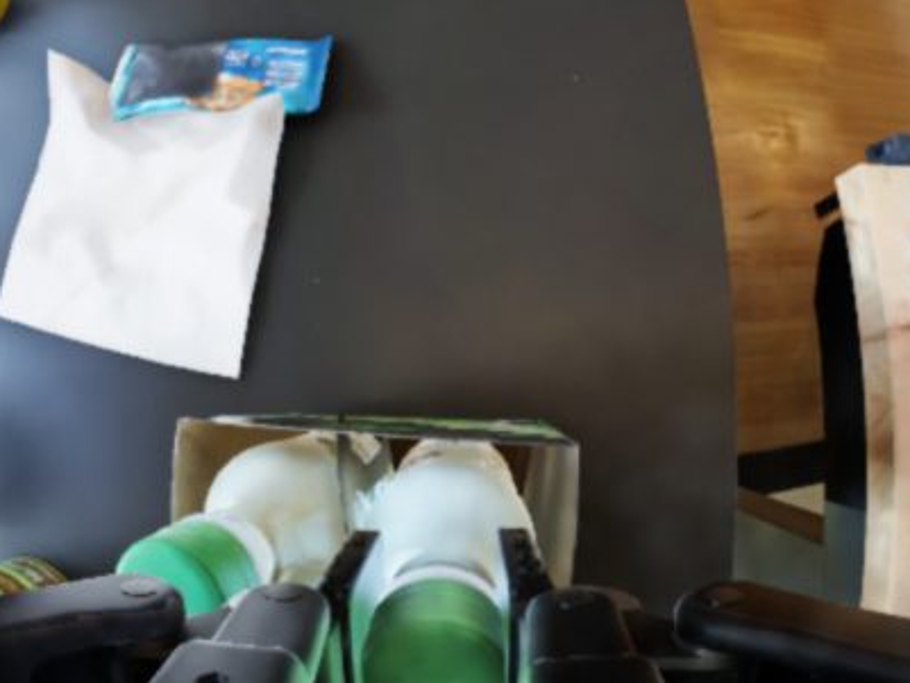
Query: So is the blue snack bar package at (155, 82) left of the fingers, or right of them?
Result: Left, that's it.
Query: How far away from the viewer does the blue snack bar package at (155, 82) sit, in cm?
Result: Around 27.2 centimeters.
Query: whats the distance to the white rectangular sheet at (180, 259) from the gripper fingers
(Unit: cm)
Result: 22.1 centimeters away.
